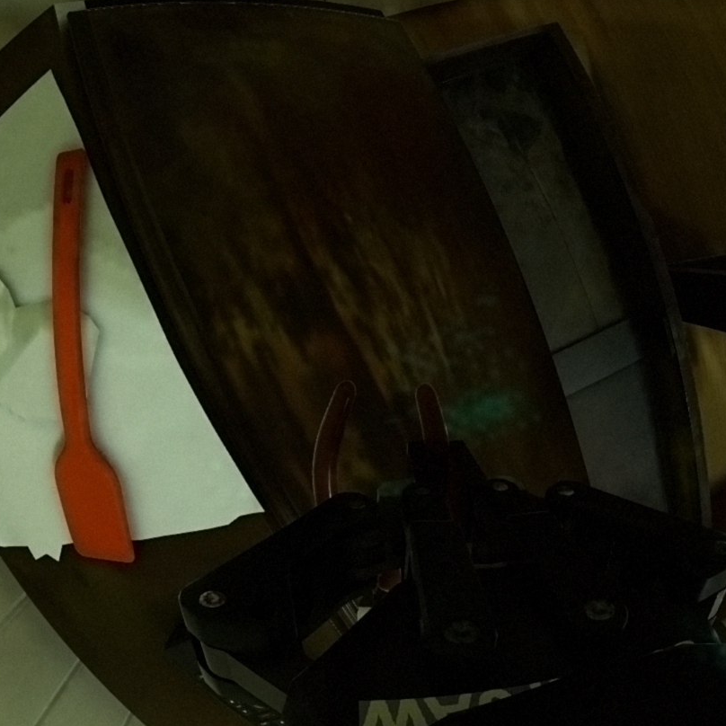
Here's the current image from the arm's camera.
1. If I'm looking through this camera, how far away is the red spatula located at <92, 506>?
240 millimeters.
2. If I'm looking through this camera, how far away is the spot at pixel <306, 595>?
99 millimeters.
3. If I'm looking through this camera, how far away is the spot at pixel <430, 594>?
73 millimeters.
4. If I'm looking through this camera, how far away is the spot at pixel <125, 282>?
221 millimeters.
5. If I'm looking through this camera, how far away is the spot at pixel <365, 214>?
315 millimeters.
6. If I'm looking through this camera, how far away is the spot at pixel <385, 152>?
338 millimeters.
